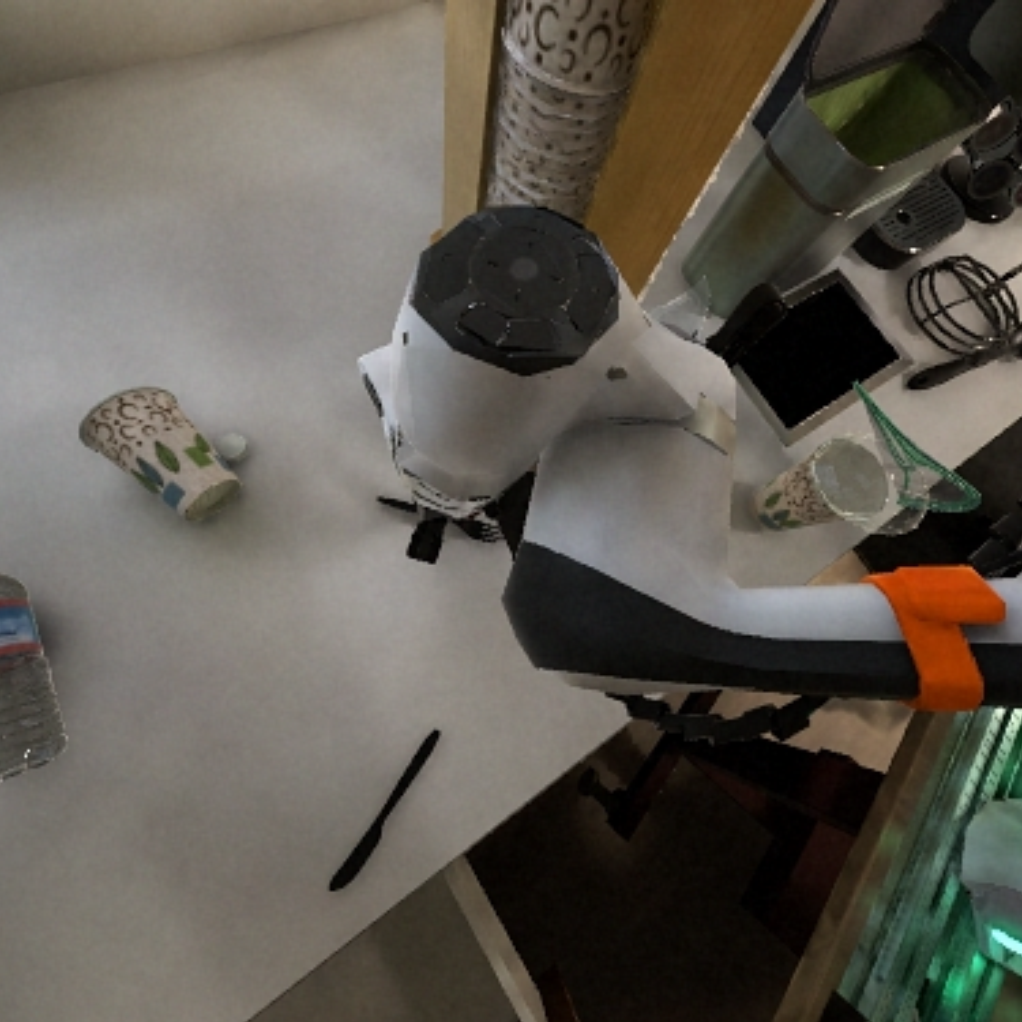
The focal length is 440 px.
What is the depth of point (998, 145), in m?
0.689
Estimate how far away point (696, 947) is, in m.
1.191
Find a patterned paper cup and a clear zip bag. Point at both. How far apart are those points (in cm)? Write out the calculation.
Patterned paper cup: pixel (151, 431), depth ≈ 39.8 cm
Clear zip bag: pixel (843, 489), depth ≈ 42.5 cm
Offset across the image ≈ 65.4 cm
Depth offset = 42.5 − 39.8 = 2.7 cm
Distance = √(offset across the image² + depth offset²) = √(65.4² + 2.7²) = 65.5 cm
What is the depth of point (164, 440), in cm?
40.2
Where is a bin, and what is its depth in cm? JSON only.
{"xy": [821, 189], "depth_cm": 44.8}
